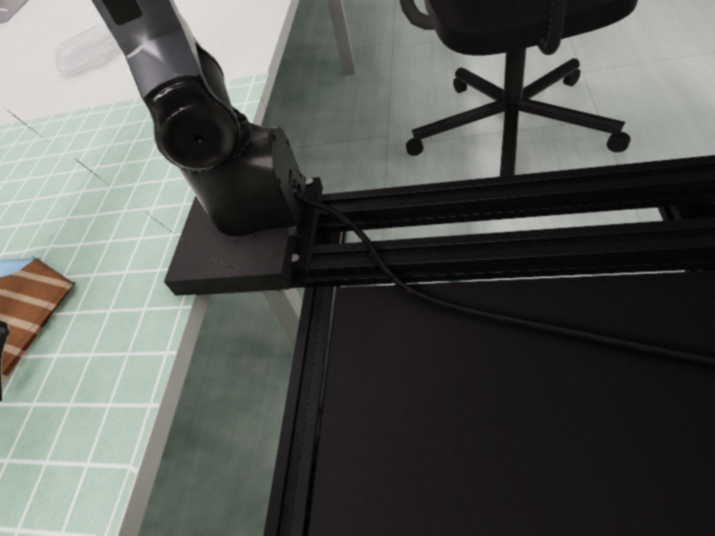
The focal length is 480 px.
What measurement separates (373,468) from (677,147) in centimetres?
149.6

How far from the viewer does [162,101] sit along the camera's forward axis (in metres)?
0.315

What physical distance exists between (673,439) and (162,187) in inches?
20.99

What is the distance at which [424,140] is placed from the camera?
5.530 feet

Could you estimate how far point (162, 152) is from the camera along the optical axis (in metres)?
0.343

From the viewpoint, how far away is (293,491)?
36.4 centimetres

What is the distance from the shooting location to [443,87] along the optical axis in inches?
72.94

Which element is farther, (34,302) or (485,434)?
(34,302)

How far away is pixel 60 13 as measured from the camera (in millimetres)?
1043

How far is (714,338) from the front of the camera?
0.373m

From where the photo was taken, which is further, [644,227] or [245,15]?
[245,15]

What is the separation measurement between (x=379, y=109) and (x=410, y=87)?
161 mm

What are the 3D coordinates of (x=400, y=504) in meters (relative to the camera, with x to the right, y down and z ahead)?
(0.029, 0.164, 0.337)

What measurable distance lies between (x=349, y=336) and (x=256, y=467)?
2.616 feet

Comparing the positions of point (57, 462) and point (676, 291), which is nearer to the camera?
point (57, 462)

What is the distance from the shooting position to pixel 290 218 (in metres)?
0.429

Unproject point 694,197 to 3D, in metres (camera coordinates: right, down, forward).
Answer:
(0.294, -0.062, 0.450)
